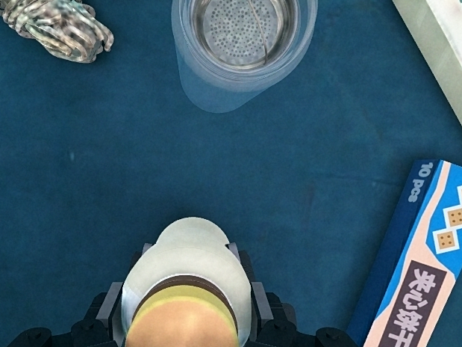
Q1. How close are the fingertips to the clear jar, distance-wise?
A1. The fingertips are 109 mm from the clear jar.

